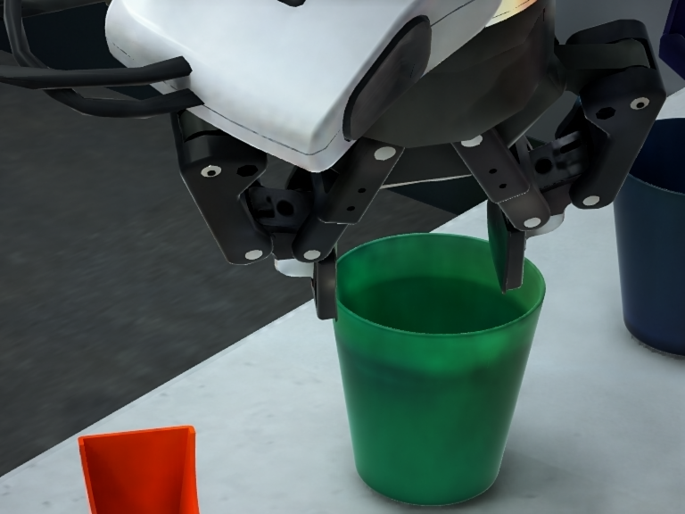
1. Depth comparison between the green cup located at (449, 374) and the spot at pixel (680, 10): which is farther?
the spot at pixel (680, 10)
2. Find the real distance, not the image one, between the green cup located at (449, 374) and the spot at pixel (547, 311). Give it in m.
0.183 m
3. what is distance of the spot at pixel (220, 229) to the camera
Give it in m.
0.631 m
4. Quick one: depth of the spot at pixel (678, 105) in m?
1.133 m
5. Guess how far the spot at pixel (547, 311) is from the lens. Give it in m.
0.929 m
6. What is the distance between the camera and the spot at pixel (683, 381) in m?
0.880 m
